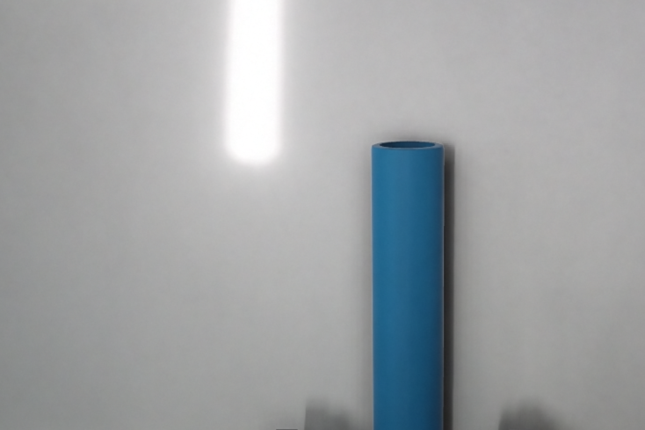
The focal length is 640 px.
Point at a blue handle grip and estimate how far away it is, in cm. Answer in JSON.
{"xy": [409, 228], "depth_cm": 10.2}
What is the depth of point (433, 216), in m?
0.104
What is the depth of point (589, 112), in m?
0.114
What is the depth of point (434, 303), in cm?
10.6
